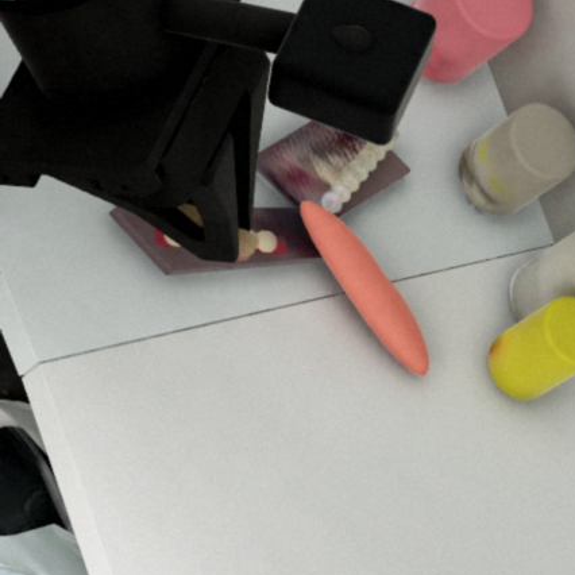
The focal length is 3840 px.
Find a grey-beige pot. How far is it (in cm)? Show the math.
Position in the image: (517, 141)
Opposite edges: (467, 195), (570, 124)
Size in pixels = √((570 - 467)² + (195 - 124)²) = 125 px
True size ≈ 4.9 cm
Distance = focal length × true size / size in pixels = 3840 × 4.9 / 125 = 150.5 cm
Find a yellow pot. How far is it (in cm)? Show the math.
Position in the image: (524, 358)
Opposite edges: (527, 317), (566, 380)
Size in pixels = √((566 - 527)² + (380 - 317)²) = 74 px
True size ≈ 2.8 cm
Distance = focal length × true size / size in pixels = 3840 × 2.8 / 74 = 145.3 cm
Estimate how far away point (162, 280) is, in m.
1.39
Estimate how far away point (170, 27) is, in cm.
121.4
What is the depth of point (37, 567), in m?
1.58
